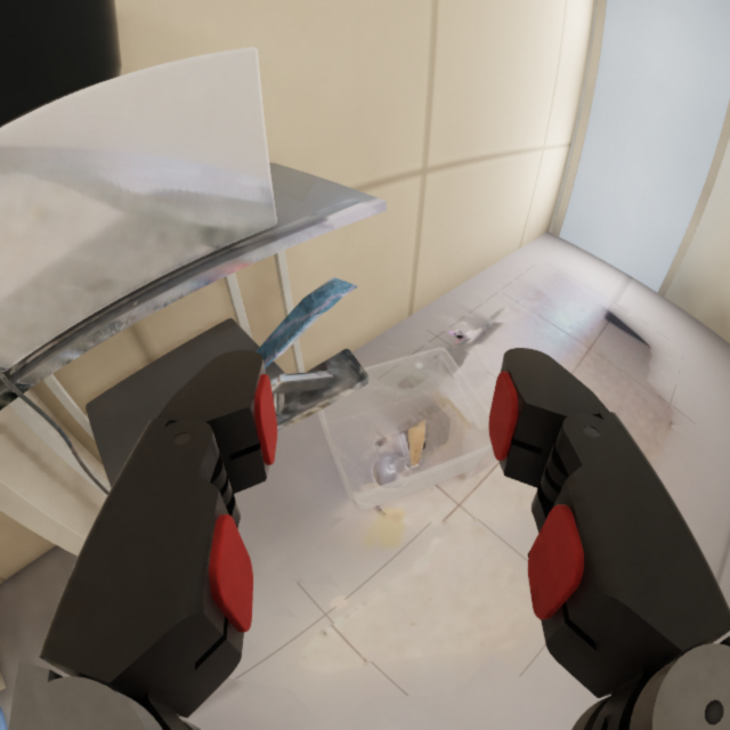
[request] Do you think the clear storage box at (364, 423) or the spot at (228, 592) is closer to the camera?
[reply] the spot at (228, 592)
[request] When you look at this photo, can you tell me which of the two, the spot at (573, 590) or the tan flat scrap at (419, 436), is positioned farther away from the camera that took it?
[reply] the tan flat scrap at (419, 436)
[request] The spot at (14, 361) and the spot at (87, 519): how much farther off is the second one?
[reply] around 27.5 centimetres
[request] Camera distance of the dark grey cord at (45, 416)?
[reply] around 35.0 centimetres
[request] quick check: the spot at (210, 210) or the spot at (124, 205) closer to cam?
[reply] the spot at (124, 205)
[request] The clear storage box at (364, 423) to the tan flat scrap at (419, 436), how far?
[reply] around 20.4 centimetres
